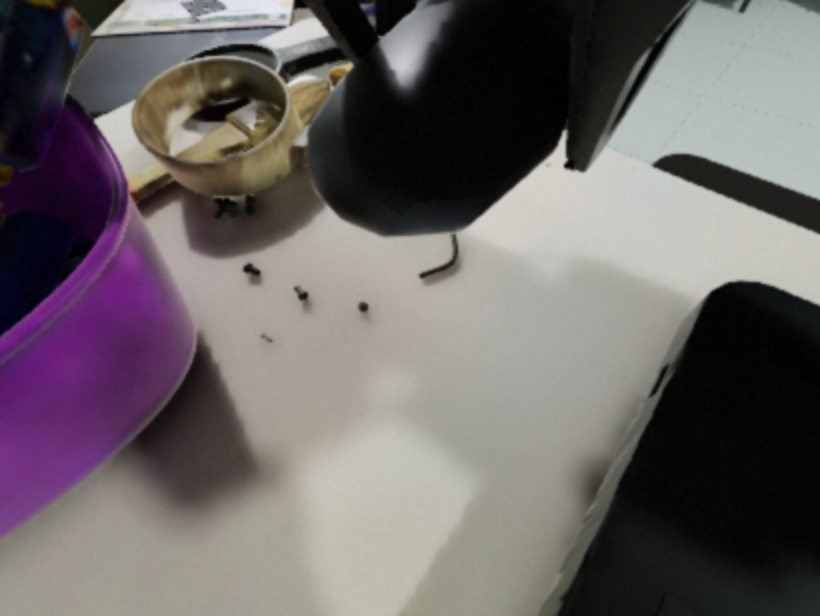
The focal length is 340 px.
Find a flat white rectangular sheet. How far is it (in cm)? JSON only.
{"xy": [139, 11], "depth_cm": 51.3}
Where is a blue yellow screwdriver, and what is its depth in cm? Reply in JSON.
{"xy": [7, 73], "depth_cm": 10.7}
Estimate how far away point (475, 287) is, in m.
0.176
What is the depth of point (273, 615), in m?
0.114
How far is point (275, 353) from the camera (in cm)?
16.4
